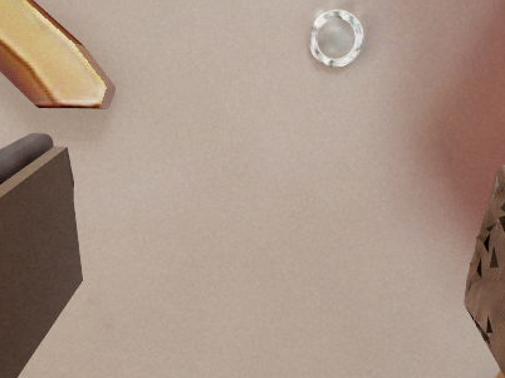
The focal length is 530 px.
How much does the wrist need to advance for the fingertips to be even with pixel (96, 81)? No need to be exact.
roughly 0.13 metres
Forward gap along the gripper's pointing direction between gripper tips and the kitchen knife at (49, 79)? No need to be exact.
roughly 0.13 metres
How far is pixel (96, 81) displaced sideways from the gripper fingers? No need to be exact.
left 0.07 metres
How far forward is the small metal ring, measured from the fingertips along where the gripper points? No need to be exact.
roughly 0.15 metres
